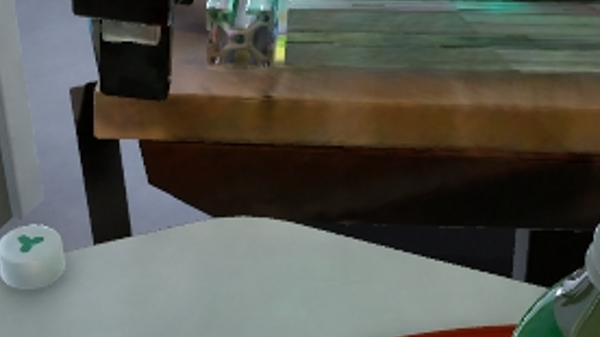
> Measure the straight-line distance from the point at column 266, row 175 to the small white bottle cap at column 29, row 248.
17.0 centimetres
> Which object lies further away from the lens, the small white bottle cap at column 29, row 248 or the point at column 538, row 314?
The small white bottle cap at column 29, row 248
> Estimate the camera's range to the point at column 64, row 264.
62.1 centimetres
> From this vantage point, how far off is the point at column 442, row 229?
144.7 centimetres
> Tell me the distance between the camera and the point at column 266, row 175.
73.6 centimetres
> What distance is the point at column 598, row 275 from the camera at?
31.3 centimetres
